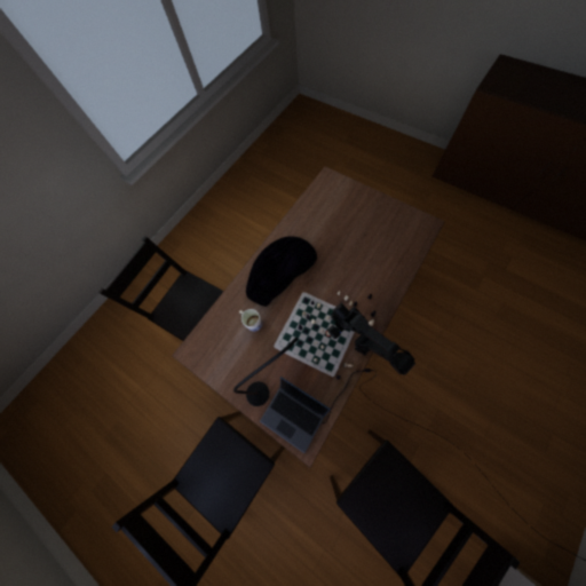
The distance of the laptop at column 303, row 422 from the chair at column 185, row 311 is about 1.10 m.
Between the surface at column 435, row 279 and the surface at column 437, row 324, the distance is 0.39 m.
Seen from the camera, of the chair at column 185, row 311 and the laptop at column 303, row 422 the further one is the chair.
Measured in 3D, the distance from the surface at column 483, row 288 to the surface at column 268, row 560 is 2.49 m.
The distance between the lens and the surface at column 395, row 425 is 1.99 m.
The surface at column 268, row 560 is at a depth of 1.77 m.
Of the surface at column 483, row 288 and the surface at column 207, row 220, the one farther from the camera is the surface at column 207, row 220.
